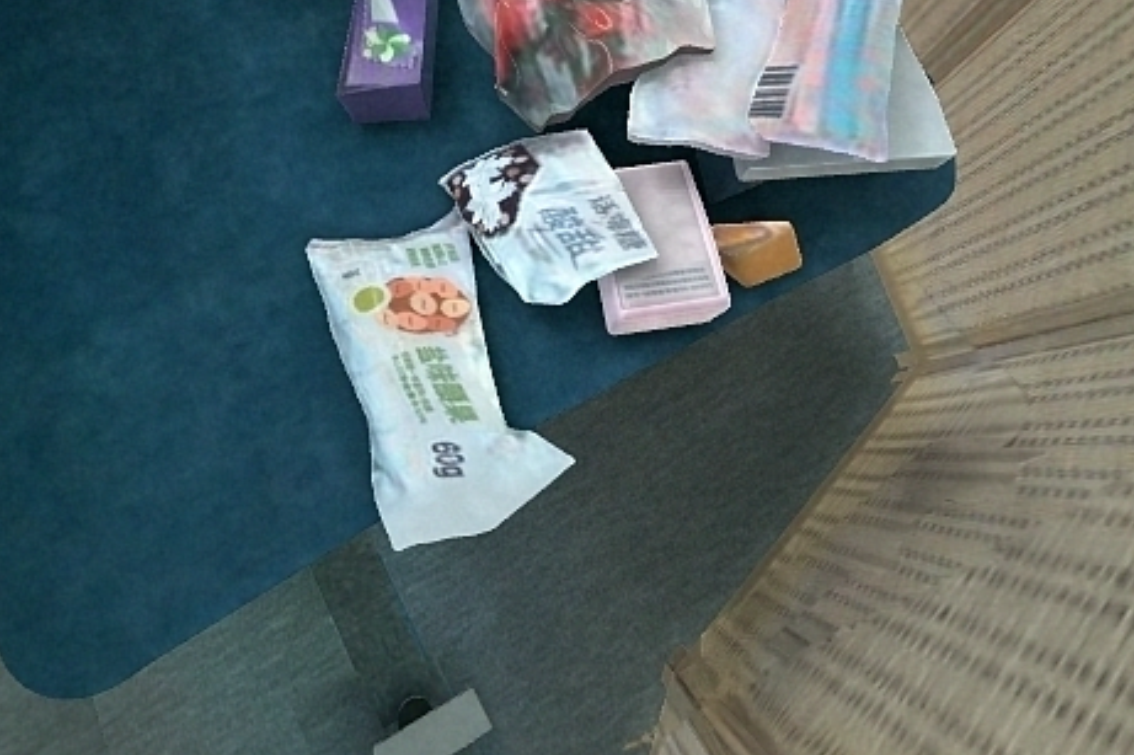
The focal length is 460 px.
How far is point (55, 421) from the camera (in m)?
0.29
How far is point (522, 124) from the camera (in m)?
0.34
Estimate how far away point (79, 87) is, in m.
0.36
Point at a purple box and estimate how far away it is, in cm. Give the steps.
Location: (377, 30)
Edges: (354, 6), (437, 12)
Apparent size = sqrt((437 - 354)^2 + (12 - 6)^2) = 83 px
True size: about 6.0 cm
Distance from the camera = focal length * true size / apparent size = 460 * 6.0 / 83 = 33.3 cm
